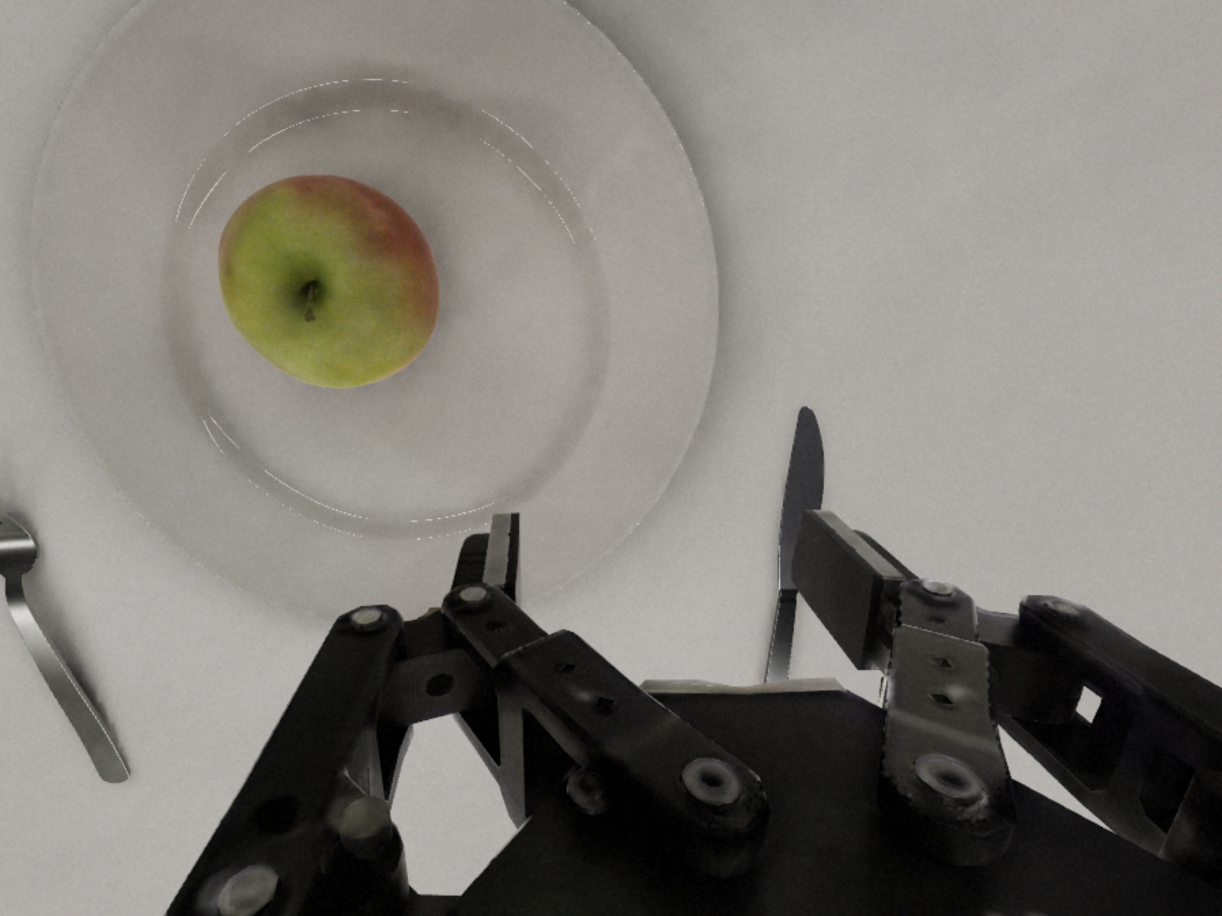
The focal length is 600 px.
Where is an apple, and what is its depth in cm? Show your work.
Position in the image: (291, 242)
Edges: (218, 281), (438, 281)
Apparent size = 438 - 218 = 220 px
Physical size ≈ 6.5 cm
Depth = focal length × physical size / apparent size = 600 × 6.5 / 220 = 17.7 cm
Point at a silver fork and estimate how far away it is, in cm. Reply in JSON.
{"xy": [19, 553], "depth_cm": 28.5}
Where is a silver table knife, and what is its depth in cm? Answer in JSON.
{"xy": [801, 469], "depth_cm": 27.3}
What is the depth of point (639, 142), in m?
0.209
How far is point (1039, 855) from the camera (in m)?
0.067
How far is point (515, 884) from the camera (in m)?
0.064
